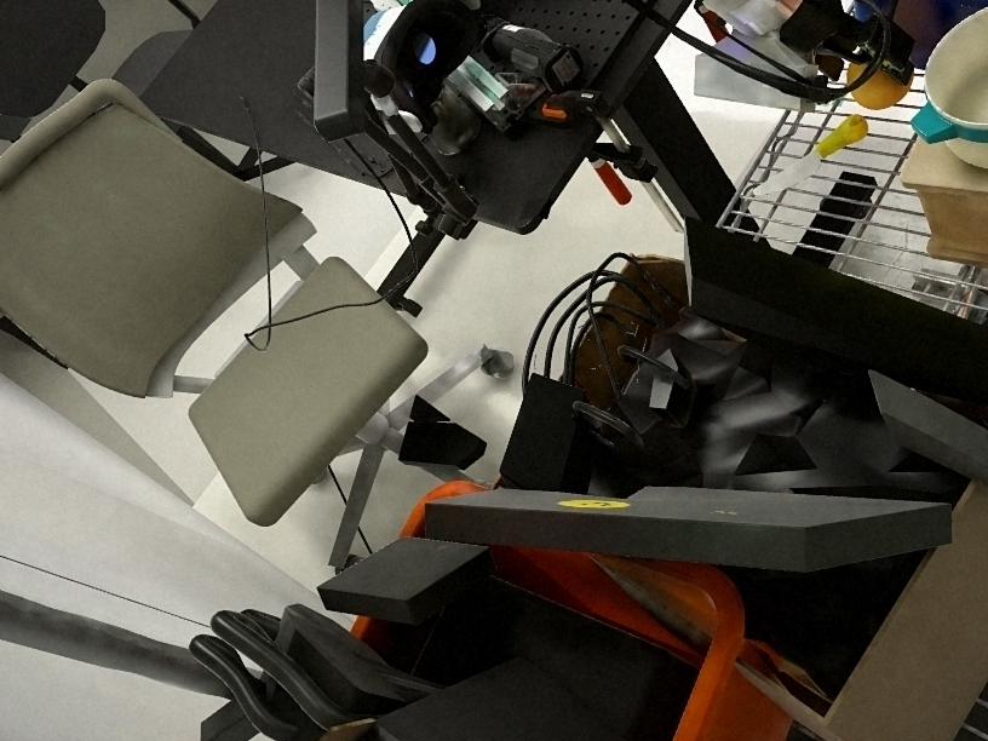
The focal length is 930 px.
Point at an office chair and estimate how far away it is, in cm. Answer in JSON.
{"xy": [109, 240], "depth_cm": 175.3}
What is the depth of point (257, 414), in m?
1.767
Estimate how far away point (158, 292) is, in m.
1.818
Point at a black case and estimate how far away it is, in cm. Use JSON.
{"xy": [380, 579], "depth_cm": 61.1}
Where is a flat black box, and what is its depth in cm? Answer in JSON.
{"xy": [759, 517], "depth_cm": 48.3}
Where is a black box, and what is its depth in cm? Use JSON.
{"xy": [929, 343], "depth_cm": 54.4}
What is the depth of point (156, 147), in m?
1.692
